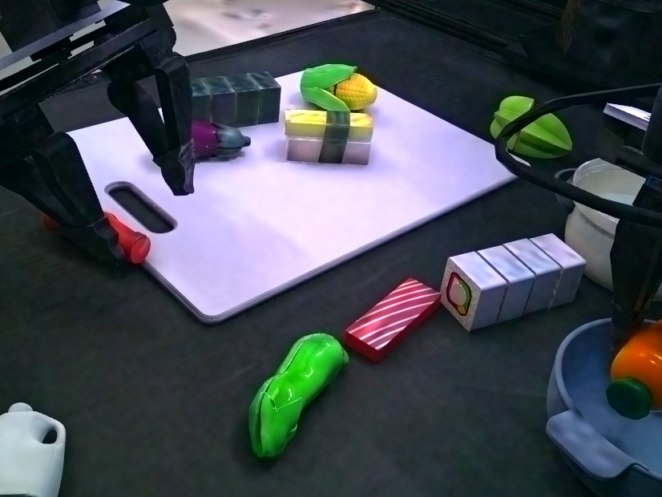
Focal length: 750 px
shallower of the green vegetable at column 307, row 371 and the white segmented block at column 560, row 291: green vegetable
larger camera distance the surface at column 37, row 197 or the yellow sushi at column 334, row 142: yellow sushi at column 334, row 142
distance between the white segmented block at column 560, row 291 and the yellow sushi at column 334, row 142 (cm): 22.7
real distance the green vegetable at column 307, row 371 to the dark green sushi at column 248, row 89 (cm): 33.9
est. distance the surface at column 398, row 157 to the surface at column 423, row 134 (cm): 5.8
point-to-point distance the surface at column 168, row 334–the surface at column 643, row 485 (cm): 27.7
